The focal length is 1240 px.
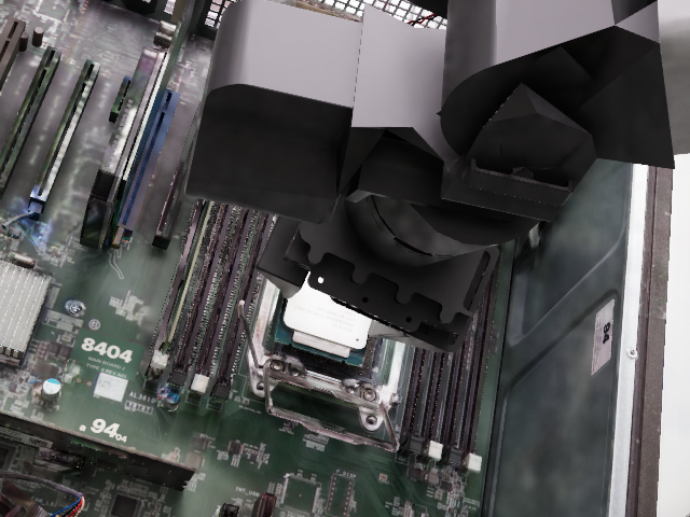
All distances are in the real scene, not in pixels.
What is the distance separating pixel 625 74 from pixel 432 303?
0.200 metres

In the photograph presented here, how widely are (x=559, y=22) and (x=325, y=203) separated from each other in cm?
10.7

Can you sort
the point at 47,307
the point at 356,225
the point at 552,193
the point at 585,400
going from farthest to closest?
the point at 47,307, the point at 585,400, the point at 356,225, the point at 552,193

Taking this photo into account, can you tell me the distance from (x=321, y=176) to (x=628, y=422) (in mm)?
158

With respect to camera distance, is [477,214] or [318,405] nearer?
[477,214]

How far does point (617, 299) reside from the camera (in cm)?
52.8

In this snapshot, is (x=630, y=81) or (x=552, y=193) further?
(x=552, y=193)

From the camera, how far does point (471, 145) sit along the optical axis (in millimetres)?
361

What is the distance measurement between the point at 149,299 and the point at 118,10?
0.174m

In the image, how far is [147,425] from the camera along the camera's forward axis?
1.850 feet

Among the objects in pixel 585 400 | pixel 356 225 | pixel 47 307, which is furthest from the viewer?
pixel 47 307

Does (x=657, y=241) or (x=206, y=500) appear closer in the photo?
(x=657, y=241)

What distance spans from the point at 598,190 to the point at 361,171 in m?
0.236

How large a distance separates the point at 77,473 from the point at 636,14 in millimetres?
328

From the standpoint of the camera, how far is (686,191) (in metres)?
0.772

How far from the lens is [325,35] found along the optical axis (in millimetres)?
391

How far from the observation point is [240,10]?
0.390 meters

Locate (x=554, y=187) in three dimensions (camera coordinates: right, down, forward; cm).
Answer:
(6.1, -2.0, 35.8)

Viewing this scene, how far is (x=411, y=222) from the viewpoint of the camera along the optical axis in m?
0.420

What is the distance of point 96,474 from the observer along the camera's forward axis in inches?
21.52

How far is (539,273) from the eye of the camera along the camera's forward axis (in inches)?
25.53

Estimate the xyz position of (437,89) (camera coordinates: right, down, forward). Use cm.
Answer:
(2.9, -5.3, 39.0)

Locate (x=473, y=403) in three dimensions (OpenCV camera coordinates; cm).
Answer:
(6.5, 7.3, 61.9)
